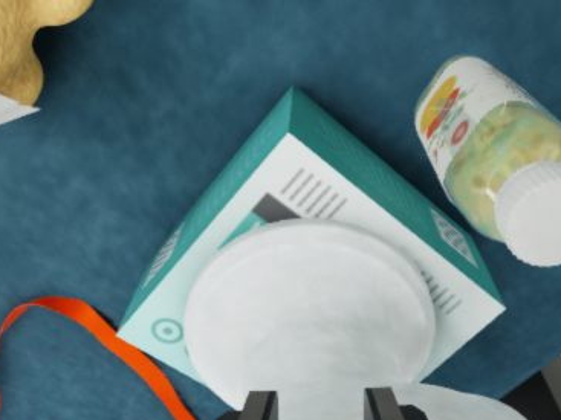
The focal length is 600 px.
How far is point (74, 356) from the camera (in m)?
0.472
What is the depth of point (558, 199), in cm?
23.7
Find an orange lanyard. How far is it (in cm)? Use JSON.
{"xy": [109, 338], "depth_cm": 45.9}
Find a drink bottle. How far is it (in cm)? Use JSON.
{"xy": [512, 133], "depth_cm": 26.1}
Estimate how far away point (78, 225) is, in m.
0.415
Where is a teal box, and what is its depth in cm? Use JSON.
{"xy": [288, 148], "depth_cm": 30.1}
